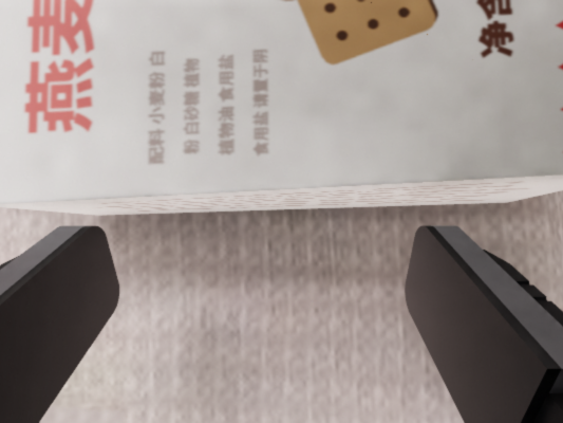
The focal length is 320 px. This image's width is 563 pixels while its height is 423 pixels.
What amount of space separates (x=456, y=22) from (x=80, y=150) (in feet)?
0.283

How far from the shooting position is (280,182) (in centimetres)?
6.9

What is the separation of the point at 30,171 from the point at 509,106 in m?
0.104

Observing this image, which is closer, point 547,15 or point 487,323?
point 487,323

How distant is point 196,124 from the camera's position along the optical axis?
0.070 m

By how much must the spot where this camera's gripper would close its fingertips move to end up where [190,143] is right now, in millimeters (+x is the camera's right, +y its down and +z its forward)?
(-15, -26, -4)

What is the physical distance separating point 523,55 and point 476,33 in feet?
0.036

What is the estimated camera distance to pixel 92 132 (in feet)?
0.232

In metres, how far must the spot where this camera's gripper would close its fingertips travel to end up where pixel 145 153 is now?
0.035

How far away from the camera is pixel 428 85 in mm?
70

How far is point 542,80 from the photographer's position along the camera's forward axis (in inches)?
2.73

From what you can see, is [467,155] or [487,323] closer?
[487,323]

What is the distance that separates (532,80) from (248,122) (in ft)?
0.203

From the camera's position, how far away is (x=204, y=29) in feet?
0.235

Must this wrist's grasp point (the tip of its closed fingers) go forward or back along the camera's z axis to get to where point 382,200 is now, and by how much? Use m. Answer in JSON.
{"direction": "forward", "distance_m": 0.026}

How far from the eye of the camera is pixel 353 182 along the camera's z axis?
0.069 metres

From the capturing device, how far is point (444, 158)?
0.069 metres

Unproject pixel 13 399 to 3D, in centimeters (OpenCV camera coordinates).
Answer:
(-3.9, 2.7, 4.8)

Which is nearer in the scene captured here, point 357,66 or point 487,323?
point 487,323

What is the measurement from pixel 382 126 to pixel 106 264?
67 millimetres

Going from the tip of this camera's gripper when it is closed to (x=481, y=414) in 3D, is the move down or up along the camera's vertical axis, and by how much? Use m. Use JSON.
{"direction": "down", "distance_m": 0.018}

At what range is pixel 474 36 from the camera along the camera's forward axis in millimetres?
70

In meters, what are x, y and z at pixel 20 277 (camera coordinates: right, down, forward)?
(-0.041, 0.010, 0.051)

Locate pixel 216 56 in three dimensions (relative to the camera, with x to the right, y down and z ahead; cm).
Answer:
(-1.4, -3.4, 7.1)

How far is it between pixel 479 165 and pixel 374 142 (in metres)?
0.023
